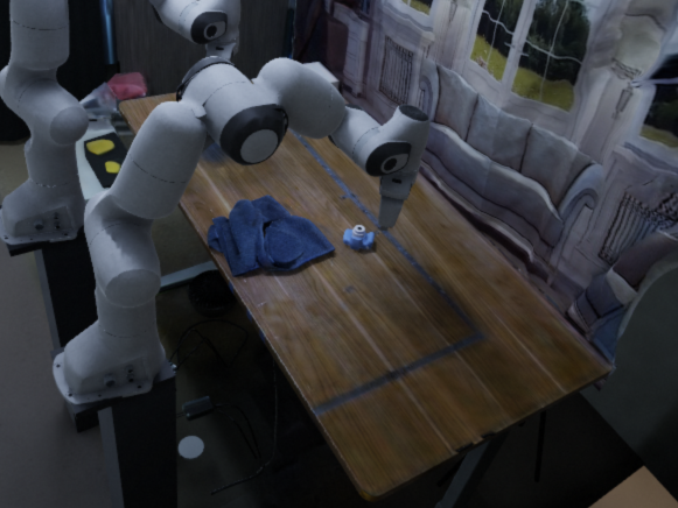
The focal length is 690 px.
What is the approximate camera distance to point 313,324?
1.637 metres

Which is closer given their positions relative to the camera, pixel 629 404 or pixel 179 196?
pixel 179 196

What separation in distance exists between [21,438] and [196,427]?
0.555 metres

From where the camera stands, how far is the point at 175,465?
1739mm

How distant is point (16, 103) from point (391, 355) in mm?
1001

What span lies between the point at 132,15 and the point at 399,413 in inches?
99.32

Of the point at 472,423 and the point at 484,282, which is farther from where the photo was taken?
the point at 484,282

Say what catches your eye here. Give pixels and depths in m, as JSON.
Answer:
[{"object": "blue towel", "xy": [245, 232], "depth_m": 1.739}]

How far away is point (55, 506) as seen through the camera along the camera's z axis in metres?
2.102

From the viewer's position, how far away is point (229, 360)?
2586 millimetres

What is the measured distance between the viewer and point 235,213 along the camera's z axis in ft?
5.811

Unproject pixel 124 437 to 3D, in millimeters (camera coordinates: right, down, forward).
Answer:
(-476, 408, 1531)

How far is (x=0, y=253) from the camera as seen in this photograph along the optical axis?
279.4 centimetres

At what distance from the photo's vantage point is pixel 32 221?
1649mm

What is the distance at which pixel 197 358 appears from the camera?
2.572m

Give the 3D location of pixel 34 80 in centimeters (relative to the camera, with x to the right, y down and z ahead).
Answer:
(-65.7, -37.4, 148.5)

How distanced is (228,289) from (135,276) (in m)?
1.623

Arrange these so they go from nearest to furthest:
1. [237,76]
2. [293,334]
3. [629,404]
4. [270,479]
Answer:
[237,76] < [293,334] < [270,479] < [629,404]
